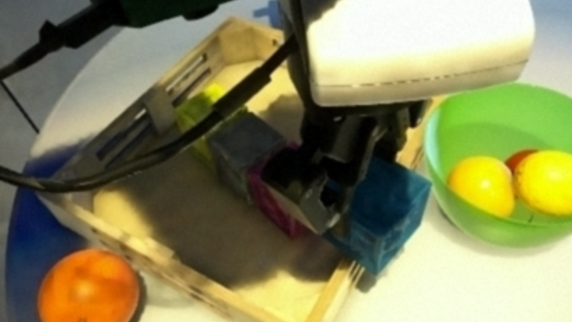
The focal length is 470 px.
Determine whether the orange fruit at (81, 293) is located at a distance greater than 600 millimetres from the camera.
No

Which one's nearer, the point at (211, 181) or the yellow lemon at (544, 178)?
The yellow lemon at (544, 178)

Is the point at (81, 90) further back in the scene than the point at (298, 245)?
Yes

From where the camera stands, is the point at (554, 248) or the point at (95, 195) closer?
The point at (554, 248)

how far the orange fruit at (81, 293) from the yellow lemon at (544, 178)
Spell it out.
Three hundred fifty-two millimetres

Quick check: how far is the point at (298, 245) from the point at (81, 90)? Spell it out.
Three hundred sixty-one millimetres

Camera distance of the point at (104, 132)? Spell it out.
Four hundred sixty-seven millimetres

Find the distance between the point at (200, 263) and the camera. Spell it out.
Four hundred sixteen millimetres

